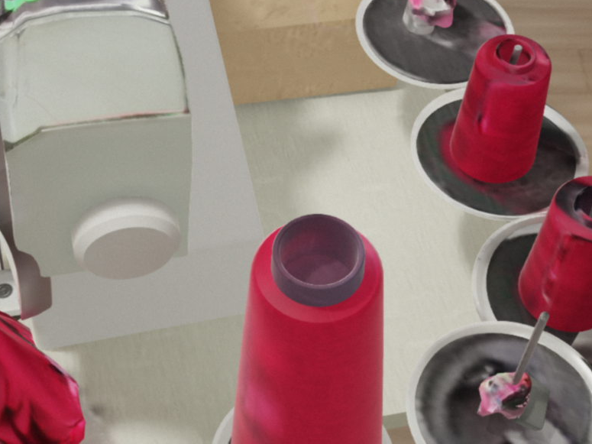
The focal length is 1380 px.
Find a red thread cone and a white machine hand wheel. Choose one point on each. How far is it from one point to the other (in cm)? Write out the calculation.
Red thread cone: pixel (486, 115), depth ≈ 95.0 cm
White machine hand wheel: pixel (135, 230), depth ≈ 80.3 cm
Gap in the image plane ≈ 23.0 cm
Depth gap = 95.0 - 80.3 = 14.7 cm
Total distance = sqrt(gap in the image plane^2 + depth gap^2) = sqrt(23.0^2 + 14.7^2) = 27.3 cm
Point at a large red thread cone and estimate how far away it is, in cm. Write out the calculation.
Position in the image: (296, 344)
Edge pixels: (243, 328), (383, 330)
Span in the image = sqrt((383 - 243)^2 + (330 - 328)^2) = 140 px
Actual span ≈ 6.8 cm
Depth = focal length * actual span / span in the image = 1380 * 6.8 / 140 = 67.0 cm
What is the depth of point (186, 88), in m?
0.775
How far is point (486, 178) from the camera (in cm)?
99.1
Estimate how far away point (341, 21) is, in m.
1.134
